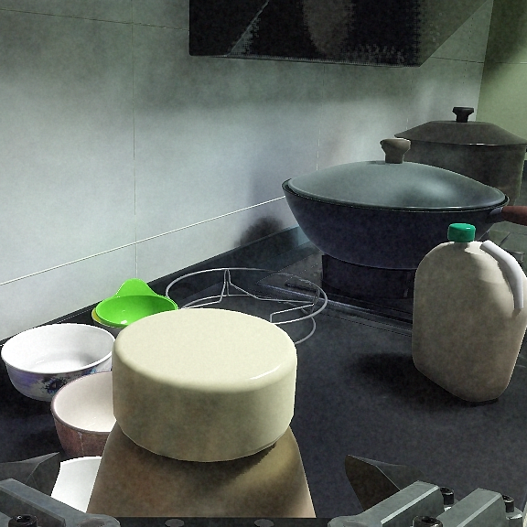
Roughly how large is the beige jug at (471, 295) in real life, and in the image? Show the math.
True size ≈ 18.1 cm
Edges: (443, 388), (489, 240)
Apparent size = √((489 − 443)² + (388 − 240)²) = 155 px
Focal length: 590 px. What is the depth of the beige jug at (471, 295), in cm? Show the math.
Distance from the camera = focal length × true size / apparent size = 590 × 18.1 / 155 = 68.9 cm
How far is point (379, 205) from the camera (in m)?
0.852
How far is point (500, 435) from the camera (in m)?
0.612
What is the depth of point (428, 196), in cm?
86.4
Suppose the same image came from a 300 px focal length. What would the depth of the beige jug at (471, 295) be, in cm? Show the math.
Distance from the camera = focal length × true size / apparent size = 300 × 18.1 / 155 = 35.0 cm
